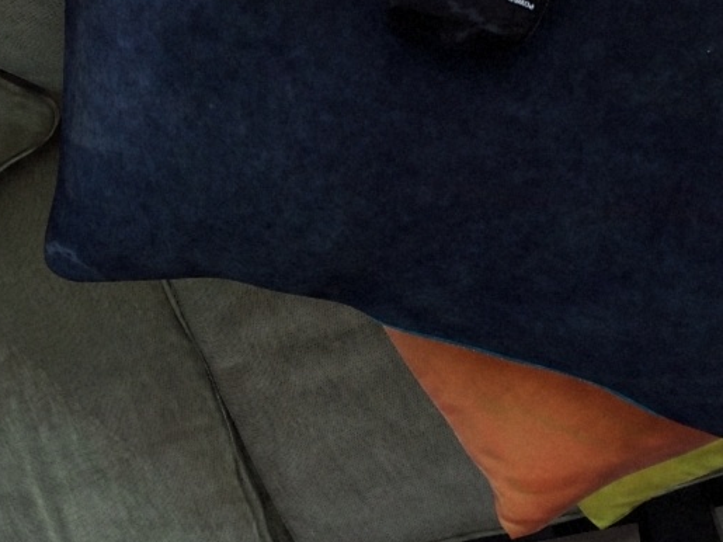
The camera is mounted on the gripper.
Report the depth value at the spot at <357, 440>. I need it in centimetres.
Approx. 64.1 centimetres.
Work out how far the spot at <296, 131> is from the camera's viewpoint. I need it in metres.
Approx. 0.242 metres.
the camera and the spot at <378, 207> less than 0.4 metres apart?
Yes.
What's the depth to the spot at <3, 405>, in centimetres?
Approx. 76.9 centimetres.
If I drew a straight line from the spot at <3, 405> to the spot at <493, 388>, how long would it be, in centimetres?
Approx. 65.9 centimetres.
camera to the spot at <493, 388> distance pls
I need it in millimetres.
Approx. 394 millimetres.
